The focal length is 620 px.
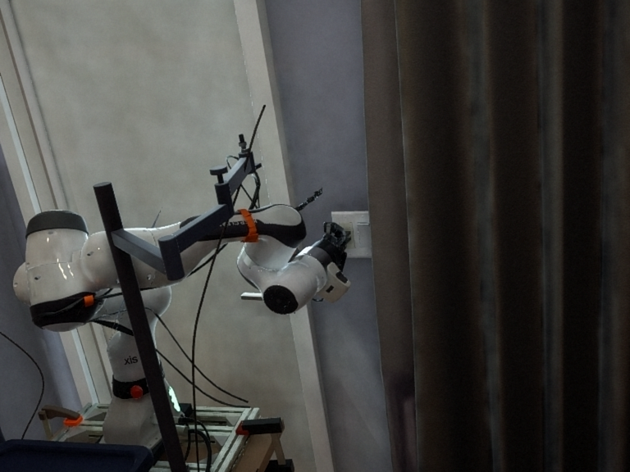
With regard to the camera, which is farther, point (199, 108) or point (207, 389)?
point (207, 389)

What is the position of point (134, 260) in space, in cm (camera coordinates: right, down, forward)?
(-31.0, 4.1, 106.5)

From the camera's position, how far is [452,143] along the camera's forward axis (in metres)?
1.29

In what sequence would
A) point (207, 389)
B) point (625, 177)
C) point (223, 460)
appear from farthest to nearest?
point (207, 389) → point (223, 460) → point (625, 177)

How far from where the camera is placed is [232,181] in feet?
3.30

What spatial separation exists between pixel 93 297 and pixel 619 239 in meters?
0.95

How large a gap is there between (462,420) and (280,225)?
27.21 inches

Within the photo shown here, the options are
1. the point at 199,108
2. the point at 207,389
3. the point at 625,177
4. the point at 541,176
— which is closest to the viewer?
the point at 625,177

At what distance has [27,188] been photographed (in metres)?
1.89

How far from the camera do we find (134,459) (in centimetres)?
122.9

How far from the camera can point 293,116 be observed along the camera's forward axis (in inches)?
58.06

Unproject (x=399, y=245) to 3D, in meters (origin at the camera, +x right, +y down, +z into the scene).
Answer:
(0.197, 0.022, 1.458)

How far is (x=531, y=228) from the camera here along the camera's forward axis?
130.4 centimetres

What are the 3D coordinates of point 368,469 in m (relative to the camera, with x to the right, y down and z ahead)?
(0.152, 0.661, 1.757)

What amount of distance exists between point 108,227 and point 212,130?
71.7 centimetres

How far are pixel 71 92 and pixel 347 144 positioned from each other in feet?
2.97

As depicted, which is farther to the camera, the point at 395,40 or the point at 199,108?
the point at 199,108

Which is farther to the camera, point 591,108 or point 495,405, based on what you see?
point 495,405

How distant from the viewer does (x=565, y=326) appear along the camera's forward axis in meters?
1.27

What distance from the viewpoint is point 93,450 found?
4.146ft

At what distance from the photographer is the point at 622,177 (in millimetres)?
1117

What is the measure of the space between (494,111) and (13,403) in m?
1.80

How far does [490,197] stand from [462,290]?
10.57 inches
